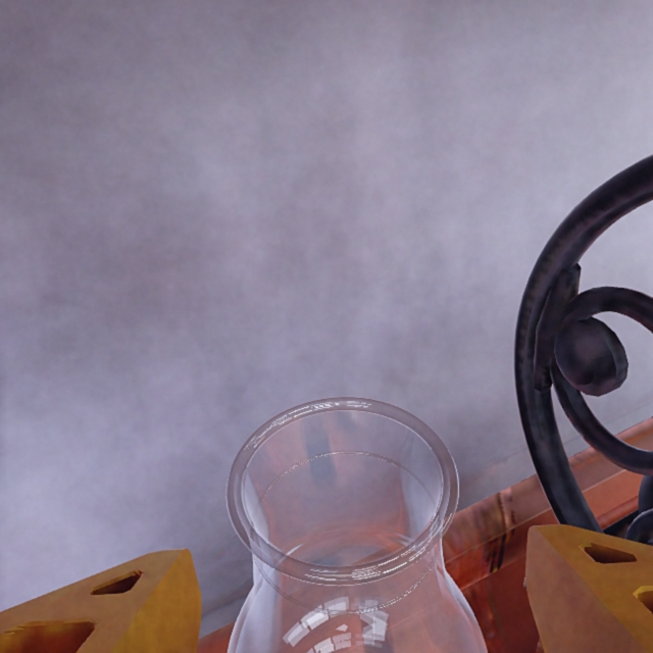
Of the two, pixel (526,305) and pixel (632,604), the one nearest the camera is pixel (632,604).
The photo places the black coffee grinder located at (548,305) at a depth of 119 mm.
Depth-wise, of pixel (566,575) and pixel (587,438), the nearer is pixel (566,575).
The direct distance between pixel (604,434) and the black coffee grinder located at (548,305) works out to 28 mm.
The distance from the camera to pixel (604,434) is 121 mm.
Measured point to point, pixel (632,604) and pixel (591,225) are 61 mm apart.
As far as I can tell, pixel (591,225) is 102 mm from the camera.
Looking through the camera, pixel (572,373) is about 118 mm away.
